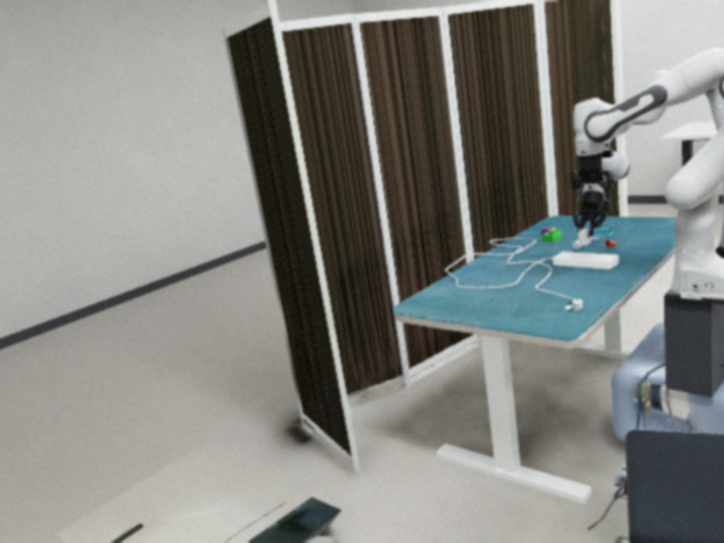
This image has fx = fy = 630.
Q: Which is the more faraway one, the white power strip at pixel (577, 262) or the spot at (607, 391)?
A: The spot at (607, 391).
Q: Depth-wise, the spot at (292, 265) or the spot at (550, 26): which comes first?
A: The spot at (292, 265).
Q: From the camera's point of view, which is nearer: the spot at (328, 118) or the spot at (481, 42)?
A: The spot at (328, 118).
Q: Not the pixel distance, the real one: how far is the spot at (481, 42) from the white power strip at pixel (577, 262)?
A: 1.32 m.
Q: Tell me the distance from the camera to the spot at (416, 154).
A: 3.01 m.
